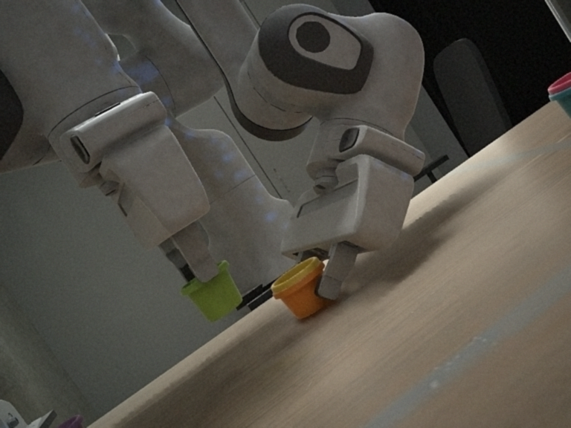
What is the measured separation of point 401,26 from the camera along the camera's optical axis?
552mm

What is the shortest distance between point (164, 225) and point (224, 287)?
0.11m

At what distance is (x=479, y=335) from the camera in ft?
0.89

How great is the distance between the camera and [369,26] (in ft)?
1.79

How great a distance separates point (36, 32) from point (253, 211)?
0.42m

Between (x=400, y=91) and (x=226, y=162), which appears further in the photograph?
(x=226, y=162)

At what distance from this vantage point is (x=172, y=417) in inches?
18.56

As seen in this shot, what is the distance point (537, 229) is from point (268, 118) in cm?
31.6

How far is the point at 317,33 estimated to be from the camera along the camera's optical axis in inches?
19.98

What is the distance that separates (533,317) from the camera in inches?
10.03

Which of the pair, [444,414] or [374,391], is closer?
[444,414]

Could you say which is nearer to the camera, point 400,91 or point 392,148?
point 392,148

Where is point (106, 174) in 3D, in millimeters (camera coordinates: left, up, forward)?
(134, 29, 412)

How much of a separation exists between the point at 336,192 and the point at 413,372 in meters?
0.26

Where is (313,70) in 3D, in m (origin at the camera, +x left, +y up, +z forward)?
(-0.025, 0.131, 0.503)

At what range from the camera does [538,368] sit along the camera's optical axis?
21.6 centimetres

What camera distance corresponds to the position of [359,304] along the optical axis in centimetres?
44.1
